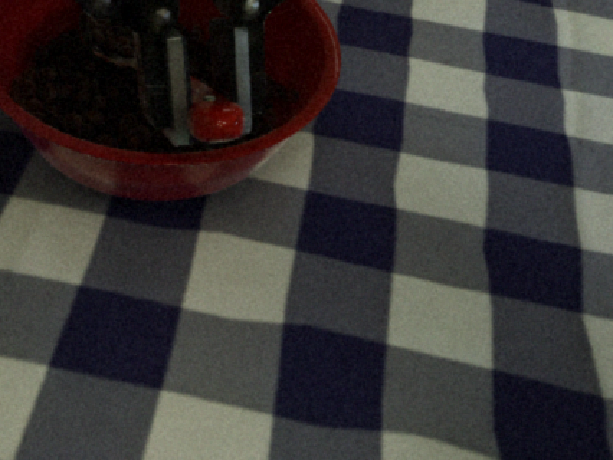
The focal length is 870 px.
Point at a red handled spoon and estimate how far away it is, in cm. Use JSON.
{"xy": [216, 115], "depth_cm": 27.4}
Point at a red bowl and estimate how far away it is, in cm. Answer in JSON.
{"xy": [5, 38], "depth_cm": 39.7}
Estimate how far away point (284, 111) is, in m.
0.42
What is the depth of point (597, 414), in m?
0.34
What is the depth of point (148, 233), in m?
0.38
